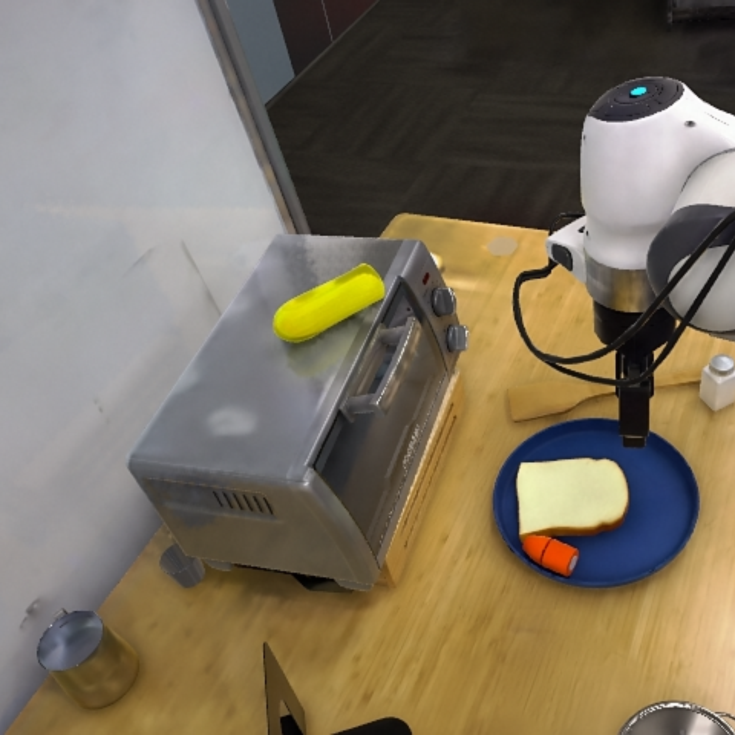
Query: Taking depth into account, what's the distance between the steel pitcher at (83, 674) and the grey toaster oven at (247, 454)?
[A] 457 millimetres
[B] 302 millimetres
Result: B
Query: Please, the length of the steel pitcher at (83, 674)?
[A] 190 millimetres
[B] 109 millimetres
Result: B
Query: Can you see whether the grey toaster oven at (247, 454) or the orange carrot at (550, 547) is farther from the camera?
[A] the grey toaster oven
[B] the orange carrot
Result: B
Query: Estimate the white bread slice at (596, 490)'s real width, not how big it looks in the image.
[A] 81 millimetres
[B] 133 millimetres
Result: B
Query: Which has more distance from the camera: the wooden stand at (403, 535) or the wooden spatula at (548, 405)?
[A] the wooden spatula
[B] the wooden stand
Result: A
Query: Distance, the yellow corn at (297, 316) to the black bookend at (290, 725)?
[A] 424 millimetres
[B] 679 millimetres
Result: A
